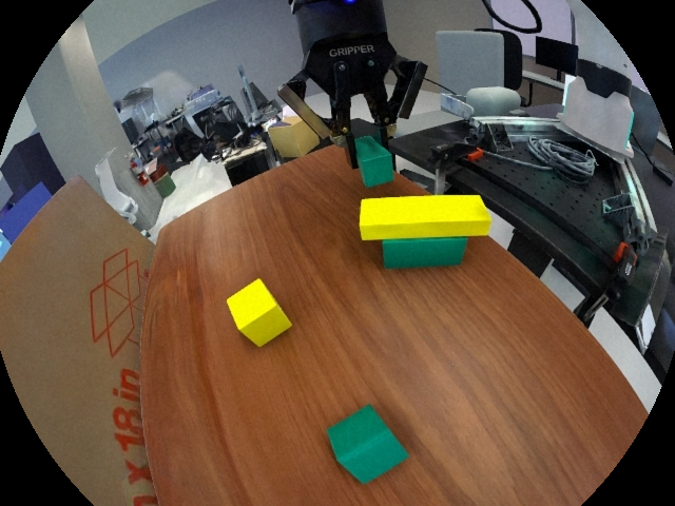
sensor-to-surface at column 194, row 444 distance	0.11 metres
the surface at column 291, row 281 depth value	0.19 metres
distance to the surface at column 282, row 258 minus distance to the yellow long block seen at column 463, row 214	0.07 metres
the coiled grey cable seen at column 563, row 166 distance to camera	0.23 metres
camera proximity the surface at column 461, row 385 vs the green rectangular block seen at column 423, row 253	The surface at column 461, row 385
